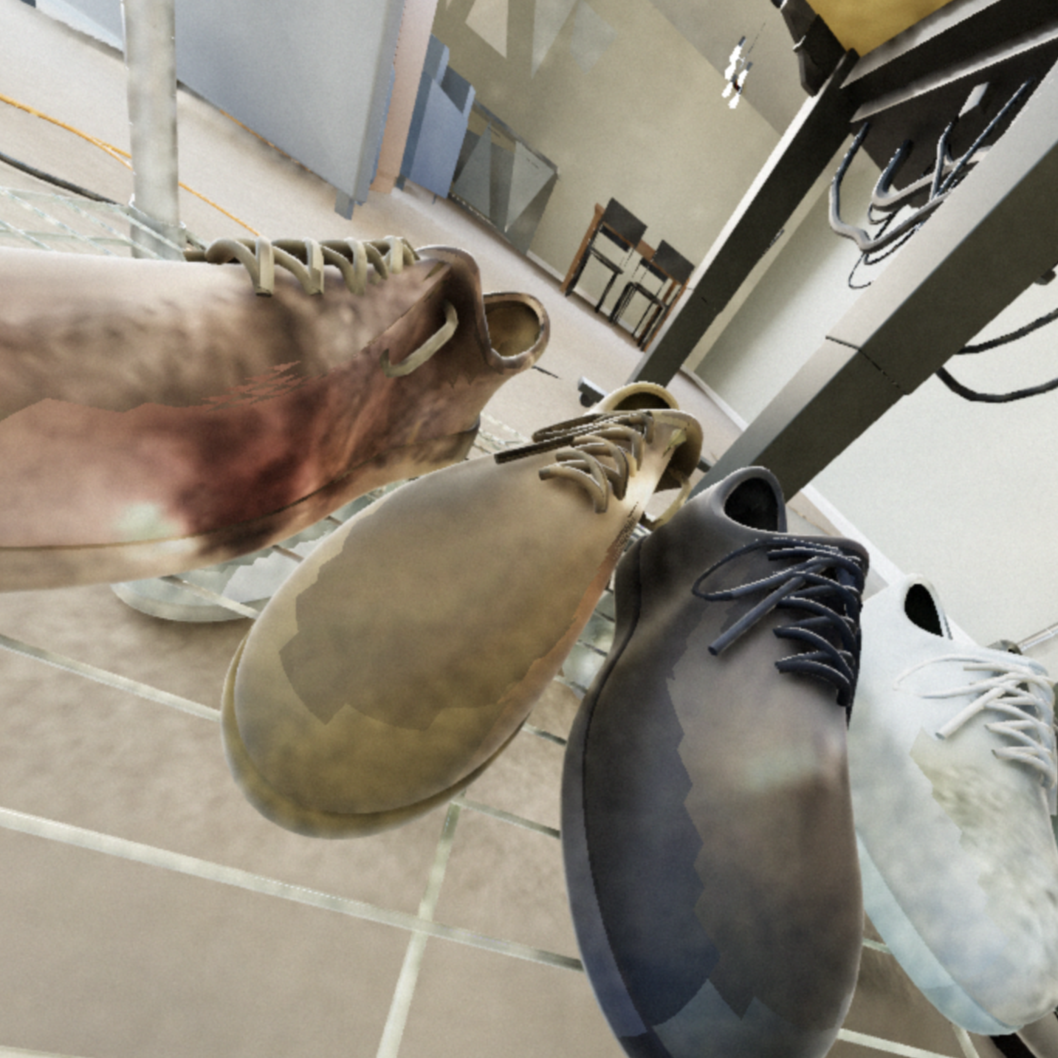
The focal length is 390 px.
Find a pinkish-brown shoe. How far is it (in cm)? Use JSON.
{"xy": [72, 384], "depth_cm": 8.5}
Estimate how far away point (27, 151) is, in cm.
54.2
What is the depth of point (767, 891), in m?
0.09
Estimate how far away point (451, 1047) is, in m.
0.19
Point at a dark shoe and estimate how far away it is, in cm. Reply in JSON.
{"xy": [708, 985], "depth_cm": 8.4}
